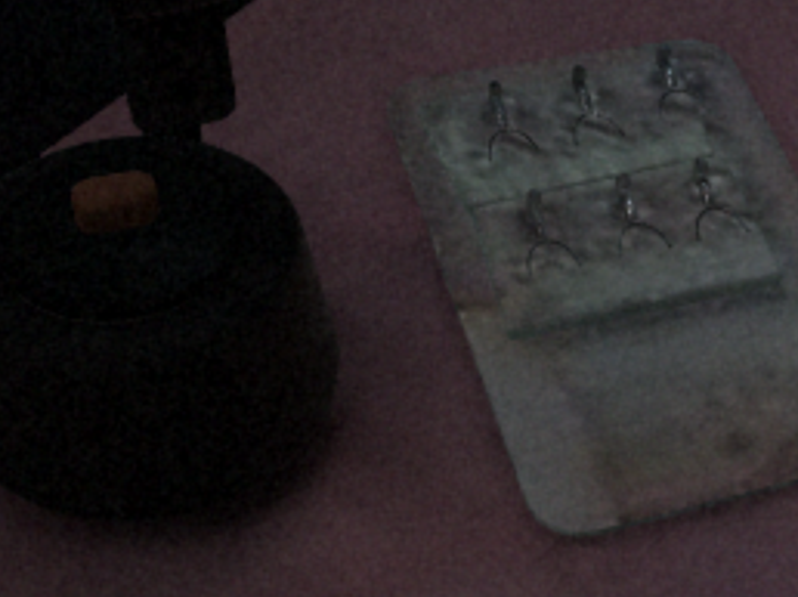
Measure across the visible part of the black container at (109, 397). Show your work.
Physical size ≈ 10.1 cm
Edges: (71, 145), (187, 512)
Size in the image = √((187 - 71)² + (512 - 145)²) = 385 px
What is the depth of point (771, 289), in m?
0.685
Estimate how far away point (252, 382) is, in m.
0.612
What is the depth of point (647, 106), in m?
0.733
